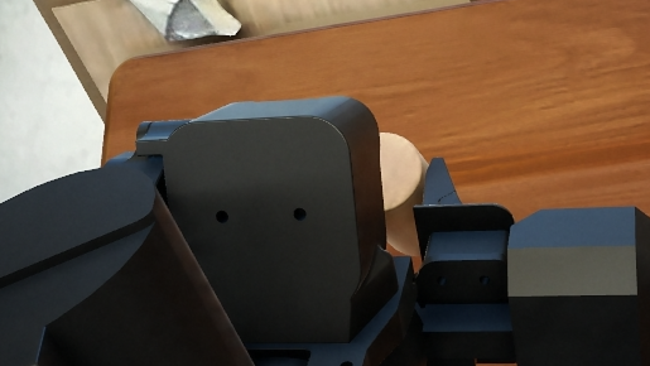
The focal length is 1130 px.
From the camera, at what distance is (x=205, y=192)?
0.912 ft

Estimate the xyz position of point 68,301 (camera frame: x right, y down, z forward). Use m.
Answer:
(-0.043, 0.020, 0.190)

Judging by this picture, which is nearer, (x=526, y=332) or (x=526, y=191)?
(x=526, y=332)

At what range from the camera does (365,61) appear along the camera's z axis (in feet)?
1.84

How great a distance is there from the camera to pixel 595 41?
529mm

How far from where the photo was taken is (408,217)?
39.1 centimetres

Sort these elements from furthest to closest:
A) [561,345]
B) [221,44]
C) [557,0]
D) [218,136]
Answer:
[221,44], [557,0], [561,345], [218,136]

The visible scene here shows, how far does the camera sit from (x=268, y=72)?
57.4 centimetres

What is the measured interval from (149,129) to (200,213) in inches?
1.04

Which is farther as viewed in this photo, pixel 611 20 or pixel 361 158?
pixel 611 20

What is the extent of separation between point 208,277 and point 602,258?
0.334 feet

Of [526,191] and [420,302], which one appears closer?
[420,302]

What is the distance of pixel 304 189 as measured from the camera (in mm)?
271

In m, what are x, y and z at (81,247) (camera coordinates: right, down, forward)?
(-0.043, 0.012, 0.203)

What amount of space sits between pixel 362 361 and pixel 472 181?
0.835ft

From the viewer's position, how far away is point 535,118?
52.0 cm

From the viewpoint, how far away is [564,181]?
50.1 centimetres

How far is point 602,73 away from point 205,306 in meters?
0.35

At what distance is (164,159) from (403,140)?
129 millimetres

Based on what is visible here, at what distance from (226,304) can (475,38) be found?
0.986 feet

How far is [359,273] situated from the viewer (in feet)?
0.89

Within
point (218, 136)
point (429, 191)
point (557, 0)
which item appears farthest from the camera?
point (557, 0)

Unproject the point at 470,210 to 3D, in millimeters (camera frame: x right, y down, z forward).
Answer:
(42, 8, 322)
